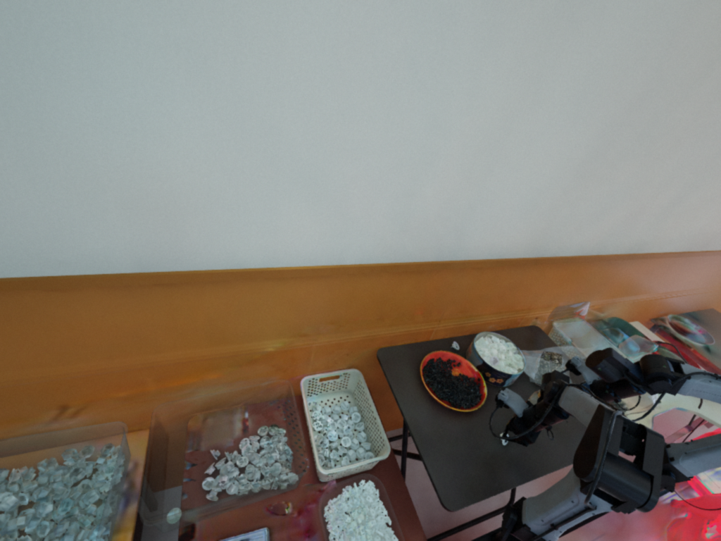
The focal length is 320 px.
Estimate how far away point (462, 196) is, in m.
0.817
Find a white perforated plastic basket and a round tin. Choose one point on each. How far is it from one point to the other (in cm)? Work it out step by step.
White perforated plastic basket: at (383, 452), depth ≈ 96.7 cm
Round tin: at (505, 381), depth ≈ 107.4 cm
Offset across the image ≈ 46.0 cm
Depth offset = 107.4 − 96.7 = 10.7 cm
Total distance = √(offset across the image² + depth offset²) = √(46.0² + 10.7²) = 47.2 cm
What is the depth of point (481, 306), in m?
1.181
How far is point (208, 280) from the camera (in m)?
0.717
